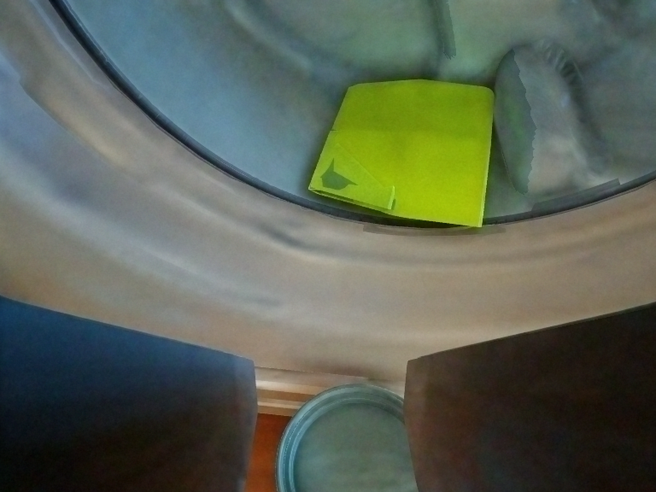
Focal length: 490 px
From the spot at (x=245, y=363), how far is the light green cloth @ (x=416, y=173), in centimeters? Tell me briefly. approx 13.5 cm
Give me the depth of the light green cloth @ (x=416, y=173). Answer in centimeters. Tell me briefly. Looks like 19.1 cm.
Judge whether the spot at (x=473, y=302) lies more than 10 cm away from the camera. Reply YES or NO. YES
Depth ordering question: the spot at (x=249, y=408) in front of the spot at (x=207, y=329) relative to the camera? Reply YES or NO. YES
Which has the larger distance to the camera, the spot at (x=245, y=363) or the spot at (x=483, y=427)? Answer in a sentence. That's the spot at (x=245, y=363).
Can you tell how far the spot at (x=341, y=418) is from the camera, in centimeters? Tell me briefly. 20.1 cm.
